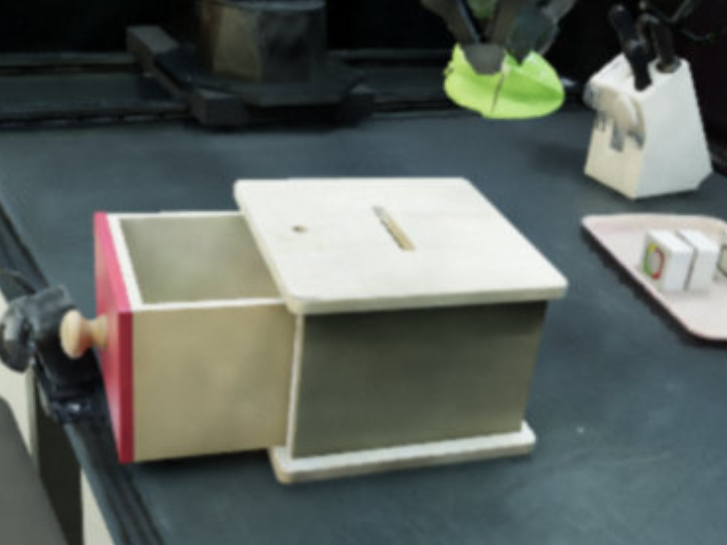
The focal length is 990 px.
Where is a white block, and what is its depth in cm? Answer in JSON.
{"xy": [611, 160], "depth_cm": 97.4}
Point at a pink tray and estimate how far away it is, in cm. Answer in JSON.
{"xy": [724, 311], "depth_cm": 77.1}
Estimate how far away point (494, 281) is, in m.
0.51
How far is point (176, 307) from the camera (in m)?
0.46
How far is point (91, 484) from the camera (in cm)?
52.4
